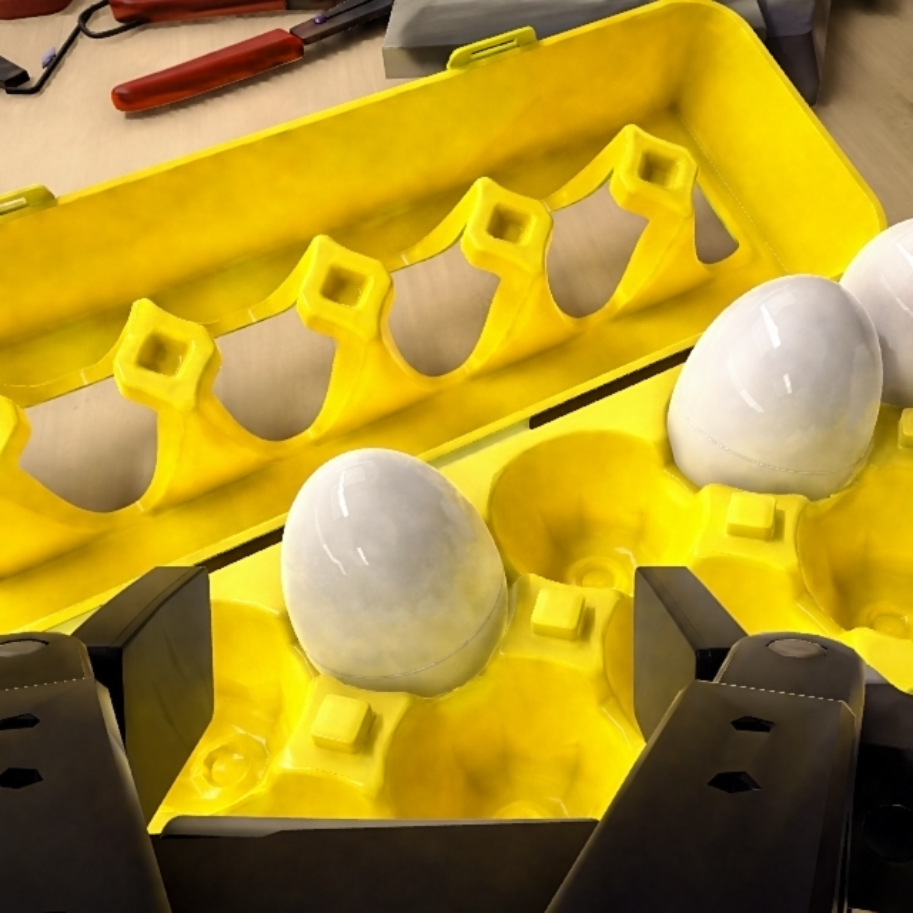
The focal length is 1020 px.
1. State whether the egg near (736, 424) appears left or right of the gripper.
Right
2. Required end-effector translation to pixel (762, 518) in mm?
Right 68 millimeters, up 2 millimeters, forward 69 millimeters
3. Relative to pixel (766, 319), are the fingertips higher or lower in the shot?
Lower
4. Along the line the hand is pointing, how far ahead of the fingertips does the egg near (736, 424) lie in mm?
80 millimeters
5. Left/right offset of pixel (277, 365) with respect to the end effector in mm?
Left 51 millimeters
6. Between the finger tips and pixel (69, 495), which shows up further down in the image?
The finger tips
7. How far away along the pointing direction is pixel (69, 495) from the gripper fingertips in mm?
142 millimeters
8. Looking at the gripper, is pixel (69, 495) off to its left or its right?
Left
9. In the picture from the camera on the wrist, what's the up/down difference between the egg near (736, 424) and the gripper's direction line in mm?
Up 21 millimeters
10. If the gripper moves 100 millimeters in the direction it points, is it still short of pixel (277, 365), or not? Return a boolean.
True
